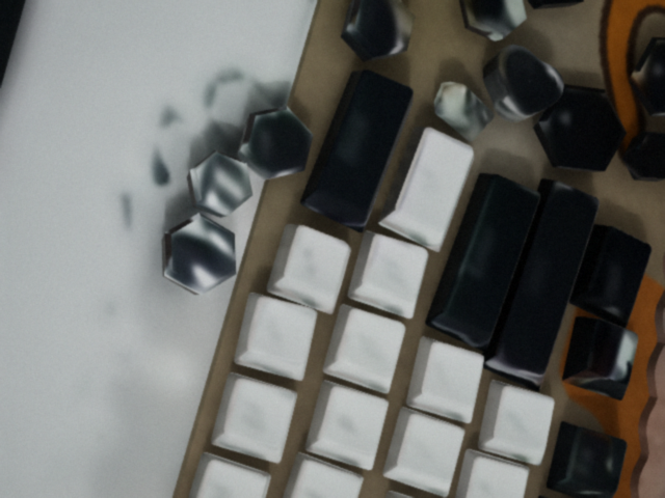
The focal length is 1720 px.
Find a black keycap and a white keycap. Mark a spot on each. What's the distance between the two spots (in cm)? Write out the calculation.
Black keycap: at (601, 458), depth ≈ 39.4 cm
White keycap: at (354, 412), depth ≈ 37.8 cm
Offset in the image plane ≈ 5.8 cm
Depth offset = 39.4 − 37.8 = 1.6 cm
Total distance = √(offset in the image plane² + depth offset²) = √(5.8² + 1.6²) = 6.0 cm
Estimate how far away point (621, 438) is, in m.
0.409
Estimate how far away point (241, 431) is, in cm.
36.9
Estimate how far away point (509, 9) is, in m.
0.411
